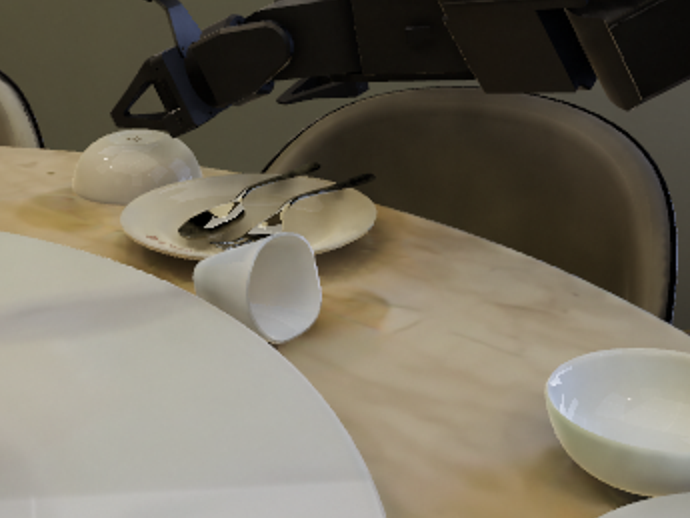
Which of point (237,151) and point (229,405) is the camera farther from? Point (237,151)
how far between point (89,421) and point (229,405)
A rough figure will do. 8 centimeters
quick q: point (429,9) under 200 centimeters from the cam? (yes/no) Yes
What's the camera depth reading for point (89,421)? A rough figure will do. 69 centimeters
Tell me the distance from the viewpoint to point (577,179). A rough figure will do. 130 centimeters
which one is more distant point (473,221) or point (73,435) Point (473,221)
